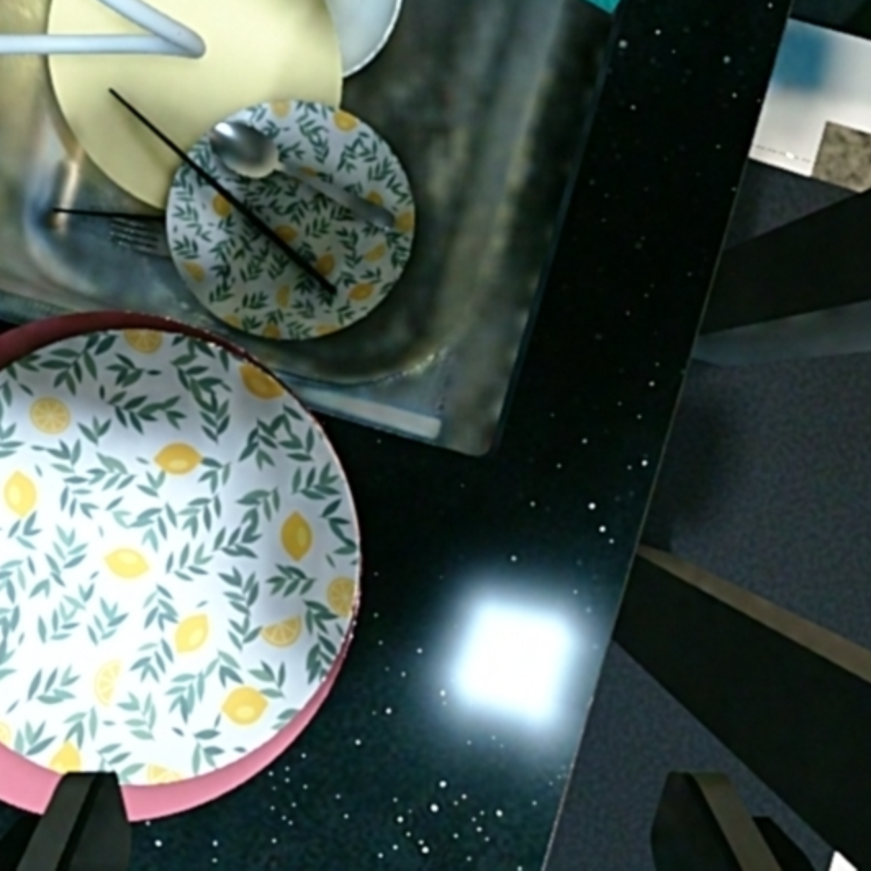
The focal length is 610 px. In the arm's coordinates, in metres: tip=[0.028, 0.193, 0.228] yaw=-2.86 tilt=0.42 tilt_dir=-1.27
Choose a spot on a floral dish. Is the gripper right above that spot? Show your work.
Floral dish: pixel (69, 493)
Going straight down, the gripper lands at: (374, 533)
Gap right in the image ≈ -0.141 m
Gap up in the image ≈ 0.021 m
Image right, in the arm's axes = (cos(yaw), sin(yaw)) = (cos(-2.86), sin(-2.86)) = (-0.961, -0.278)
Image up, in the arm's axes = (-sin(yaw), cos(yaw)) = (0.278, -0.961)
Move = gap right × image right + gap up × image up = -0.141 × (-0.961, -0.278) + 0.021 × (0.278, -0.961) = (0.141, 0.019) m
New position = tip + move = (0.028, 0.193) + (0.141, 0.019) = (0.169, 0.212) m
Distance to move = √(0.141² + 0.019²) = 0.142 m
Lined up (within 0.02 m)? 0.142 ≥ 0.02, so no
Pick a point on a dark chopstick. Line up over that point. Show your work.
Dark chopstick: pixel (302, 262)
Going straight down, the gripper lands at: (374, 533)
Gap right in the image ≈ -0.057 m
Gap up in the image ≈ 0.178 m
Image right, in the arm's axes = (cos(yaw), sin(yaw)) = (cos(-2.86), sin(-2.86)) = (-0.961, -0.278)
Image up, in the arm's axes = (-sin(yaw), cos(yaw)) = (0.278, -0.961)
Move = gap right × image right + gap up × image up = -0.057 × (-0.961, -0.278) + 0.178 × (0.278, -0.961) = (0.104, -0.155) m
New position = tip + move = (0.028, 0.193) + (0.104, -0.155) = (0.132, 0.038) m
Distance to move = √(0.104² + (-0.155)²) = 0.187 m
Lined up before the move (within 0.02 m)? 0.187 ≥ 0.02, so no
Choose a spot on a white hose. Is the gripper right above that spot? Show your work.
White hose: pixel (169, 36)
Going straight down, the gripper lands at: (374, 533)
Gap right in the image ≈ -0.106 m
Gap up in the image ≈ 0.251 m
Image right, in the arm's axes = (cos(yaw), sin(yaw)) = (cos(-2.86), sin(-2.86)) = (-0.961, -0.278)
Image up, in the arm's axes = (-sin(yaw), cos(yaw)) = (0.278, -0.961)
Move = gap right × image right + gap up × image up = -0.106 × (-0.961, -0.278) + 0.251 × (0.278, -0.961) = (0.172, -0.212) m
New position = tip + move = (0.028, 0.193) + (0.172, -0.212) = (0.200, -0.019) m
Distance to move = √(0.172² + (-0.212)²) = 0.273 m
Lined up (within 0.02 m)? 0.273 ≥ 0.02, so no
